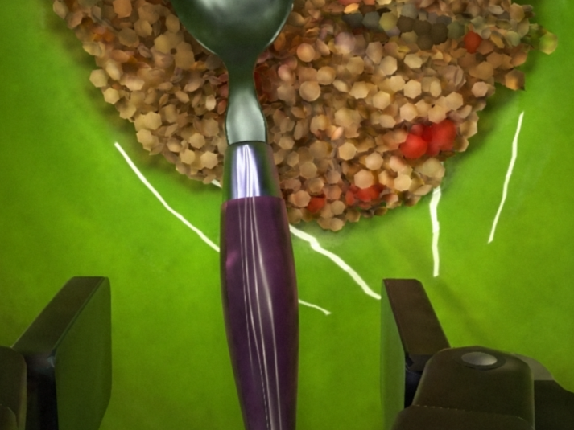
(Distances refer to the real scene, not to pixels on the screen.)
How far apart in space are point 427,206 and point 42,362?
13.8 cm

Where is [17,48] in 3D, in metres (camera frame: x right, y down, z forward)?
(-0.063, -0.039, 0.194)

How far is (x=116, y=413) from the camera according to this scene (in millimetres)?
190

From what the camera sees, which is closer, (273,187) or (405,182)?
(273,187)

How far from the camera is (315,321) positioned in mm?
218

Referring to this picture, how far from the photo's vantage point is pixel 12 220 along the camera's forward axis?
0.639 ft

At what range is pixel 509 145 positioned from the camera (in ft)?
0.69

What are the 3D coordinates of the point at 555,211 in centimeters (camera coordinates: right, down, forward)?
(6.6, -0.1, 20.3)

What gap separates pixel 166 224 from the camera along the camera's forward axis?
21.8cm

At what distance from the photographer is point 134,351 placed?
0.665ft

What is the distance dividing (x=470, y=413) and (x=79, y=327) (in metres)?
0.06

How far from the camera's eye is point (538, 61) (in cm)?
20.4

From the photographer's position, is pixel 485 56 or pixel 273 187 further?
pixel 485 56

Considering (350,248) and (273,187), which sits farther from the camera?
(350,248)

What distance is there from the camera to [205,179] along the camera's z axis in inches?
8.52

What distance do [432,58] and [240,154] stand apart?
60 millimetres

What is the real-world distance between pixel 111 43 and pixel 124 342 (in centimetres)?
7.4
